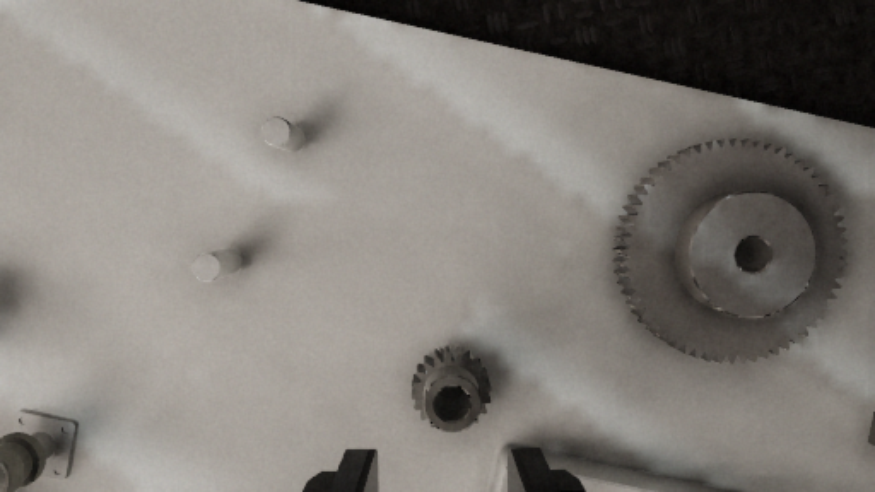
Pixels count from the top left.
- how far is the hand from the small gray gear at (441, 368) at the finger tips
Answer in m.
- 0.044 meters
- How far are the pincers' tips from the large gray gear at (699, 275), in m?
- 0.086 meters
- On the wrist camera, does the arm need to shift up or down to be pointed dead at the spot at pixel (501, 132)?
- up
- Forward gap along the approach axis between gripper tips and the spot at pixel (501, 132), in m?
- 0.052 meters
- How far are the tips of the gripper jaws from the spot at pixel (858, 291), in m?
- 0.137 meters
